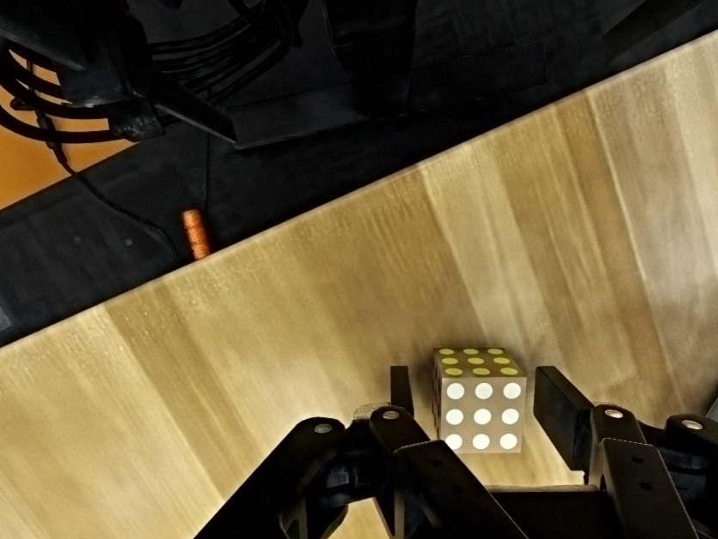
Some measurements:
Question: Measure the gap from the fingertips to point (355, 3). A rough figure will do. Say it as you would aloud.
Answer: thirty-five centimetres

